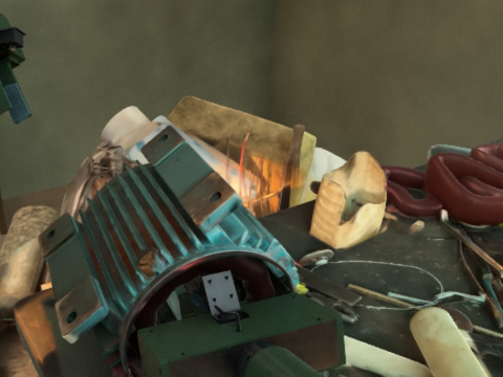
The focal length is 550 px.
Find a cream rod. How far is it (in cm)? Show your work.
Location: (447, 351)
Opposite edges: (426, 360), (463, 337)
Apparent span = √((463 − 426)² + (360 − 337)²) = 44 px
Real span ≈ 4.5 cm
Depth = focal length × real span ÷ apparent span = 550 × 4.5 ÷ 44 = 56.2 cm
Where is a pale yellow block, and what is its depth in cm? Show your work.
Location: (344, 195)
Opposite edges: (317, 192), (384, 208)
Apparent span = √((384 − 317)² + (208 − 192)²) = 69 px
Real span ≈ 10.3 cm
Depth = focal length × real span ÷ apparent span = 550 × 10.3 ÷ 69 = 82.1 cm
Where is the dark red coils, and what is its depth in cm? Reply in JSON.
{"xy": [484, 211], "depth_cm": 85.7}
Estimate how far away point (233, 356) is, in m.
0.42
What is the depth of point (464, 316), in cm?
67.1
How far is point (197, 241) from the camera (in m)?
0.48
